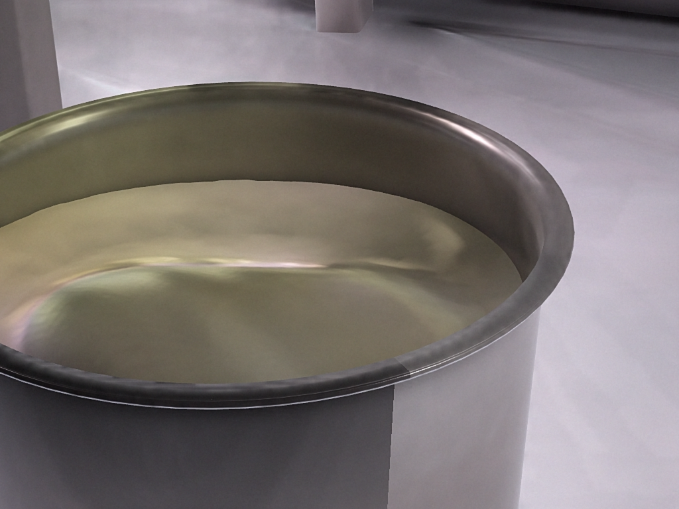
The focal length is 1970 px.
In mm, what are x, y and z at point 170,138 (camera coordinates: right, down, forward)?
(-36, -25, 425)

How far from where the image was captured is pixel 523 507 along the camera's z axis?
0.473 meters

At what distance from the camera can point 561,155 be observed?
65.8 cm

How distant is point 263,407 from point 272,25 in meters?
0.475

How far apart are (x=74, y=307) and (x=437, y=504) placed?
7.6 centimetres

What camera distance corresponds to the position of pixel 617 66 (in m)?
0.729

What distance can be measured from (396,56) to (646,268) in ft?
0.637

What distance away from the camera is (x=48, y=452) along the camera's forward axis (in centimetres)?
33.4

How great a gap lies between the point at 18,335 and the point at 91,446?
0.042 meters

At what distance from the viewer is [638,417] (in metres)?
0.507

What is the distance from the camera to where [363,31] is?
0.771 meters

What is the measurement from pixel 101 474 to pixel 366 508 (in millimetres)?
46

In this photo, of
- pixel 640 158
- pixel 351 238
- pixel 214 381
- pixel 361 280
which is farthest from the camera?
pixel 640 158

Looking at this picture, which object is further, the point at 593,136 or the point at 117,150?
the point at 593,136

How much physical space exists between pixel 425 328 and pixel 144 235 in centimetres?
7.7

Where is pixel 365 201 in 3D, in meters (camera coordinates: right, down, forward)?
(0.006, -0.011, 0.424)

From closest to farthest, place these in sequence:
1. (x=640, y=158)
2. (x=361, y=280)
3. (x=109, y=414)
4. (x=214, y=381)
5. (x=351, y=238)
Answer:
1. (x=109, y=414)
2. (x=214, y=381)
3. (x=361, y=280)
4. (x=351, y=238)
5. (x=640, y=158)

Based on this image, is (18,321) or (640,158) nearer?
(18,321)

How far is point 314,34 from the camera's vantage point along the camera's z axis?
770mm

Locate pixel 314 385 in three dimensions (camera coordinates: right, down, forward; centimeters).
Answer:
(-0.4, 2.1, 31.7)

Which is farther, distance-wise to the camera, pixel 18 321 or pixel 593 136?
pixel 593 136

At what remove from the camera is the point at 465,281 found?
391 millimetres

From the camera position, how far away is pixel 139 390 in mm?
316
